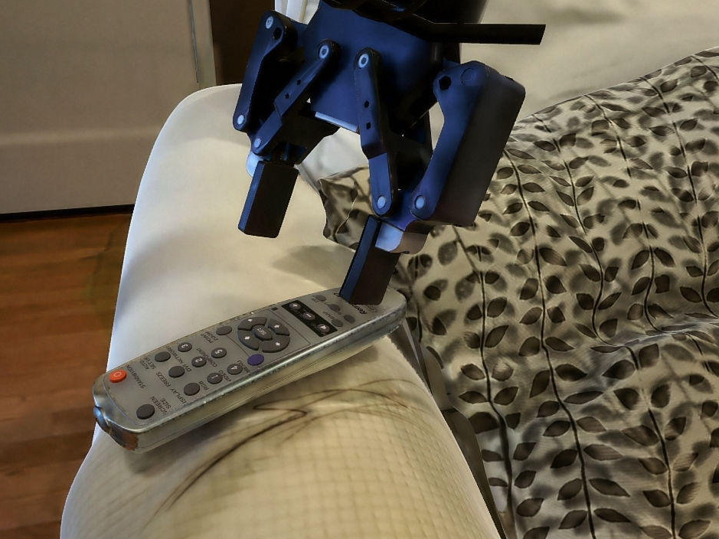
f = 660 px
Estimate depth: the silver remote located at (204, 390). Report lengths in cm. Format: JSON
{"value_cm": 27.9}
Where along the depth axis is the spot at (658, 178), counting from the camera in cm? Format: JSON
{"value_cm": 48.6}
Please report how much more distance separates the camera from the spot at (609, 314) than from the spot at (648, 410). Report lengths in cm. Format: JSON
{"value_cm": 6.3}
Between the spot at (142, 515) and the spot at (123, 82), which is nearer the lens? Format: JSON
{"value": "spot at (142, 515)"}
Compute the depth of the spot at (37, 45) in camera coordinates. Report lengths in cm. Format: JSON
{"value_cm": 164.9}
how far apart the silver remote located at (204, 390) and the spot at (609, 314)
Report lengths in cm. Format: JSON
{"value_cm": 30.7}
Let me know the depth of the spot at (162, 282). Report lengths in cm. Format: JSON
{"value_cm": 41.3}
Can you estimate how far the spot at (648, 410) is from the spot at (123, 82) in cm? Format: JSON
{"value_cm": 166.3}
